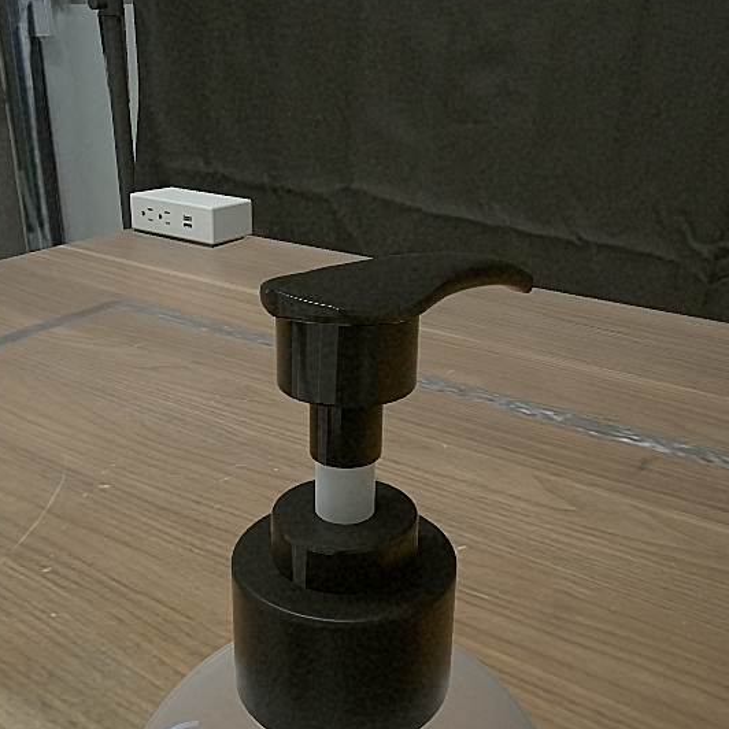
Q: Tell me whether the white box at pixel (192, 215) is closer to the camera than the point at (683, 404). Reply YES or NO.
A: NO.
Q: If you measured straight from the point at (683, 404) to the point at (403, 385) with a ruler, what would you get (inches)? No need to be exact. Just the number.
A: 20
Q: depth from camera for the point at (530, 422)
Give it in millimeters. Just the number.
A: 523
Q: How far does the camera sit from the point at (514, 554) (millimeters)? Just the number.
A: 393
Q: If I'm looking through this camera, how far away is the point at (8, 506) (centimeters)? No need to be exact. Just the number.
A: 42
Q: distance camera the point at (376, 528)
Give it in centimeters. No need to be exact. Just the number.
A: 10
